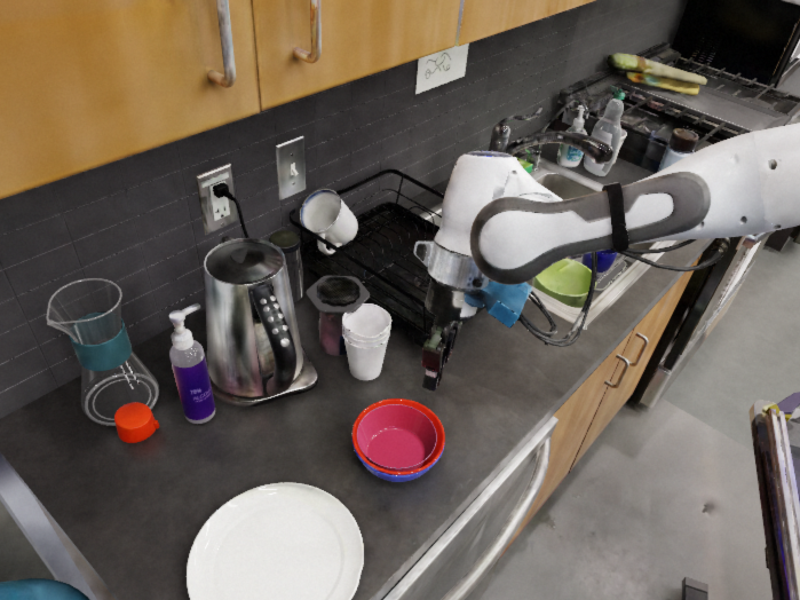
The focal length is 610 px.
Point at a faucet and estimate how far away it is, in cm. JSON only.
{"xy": [499, 143], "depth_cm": 144.5}
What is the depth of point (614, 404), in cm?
190.8
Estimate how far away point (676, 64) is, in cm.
214.8
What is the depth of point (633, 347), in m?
1.617
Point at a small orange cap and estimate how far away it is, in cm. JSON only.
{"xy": [129, 425], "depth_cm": 90.4}
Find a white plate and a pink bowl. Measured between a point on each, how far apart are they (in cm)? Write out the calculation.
White plate: pixel (274, 551), depth ≈ 81.7 cm
Pink bowl: pixel (398, 427), depth ≈ 97.5 cm
Difference across the image ≈ 21.2 cm
Depth difference = 97.5 - 81.7 = 15.8 cm
Straight-line distance = √(difference across the image² + depth difference²) = √(21.2² + 15.8²) = 26.4 cm
